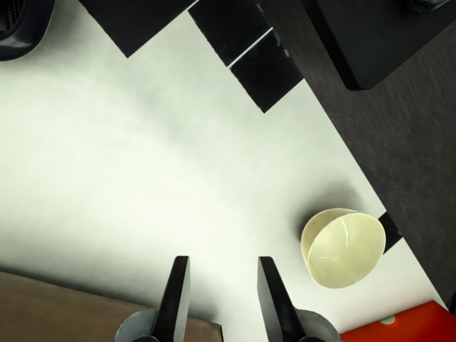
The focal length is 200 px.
- What forward distance along the gripper's pointing direction separates the fingertips from the cream bowl at (340, 240)?
- 114 mm
- How far should the end effector advance along its axis to be level with point (32, 136)?
- 63 mm
- Forward gap along the approach axis between gripper tips and point (412, 271)?
- 145 mm
- Must the end effector translate rightward to align with the cream bowl at (340, 240)?
- yes
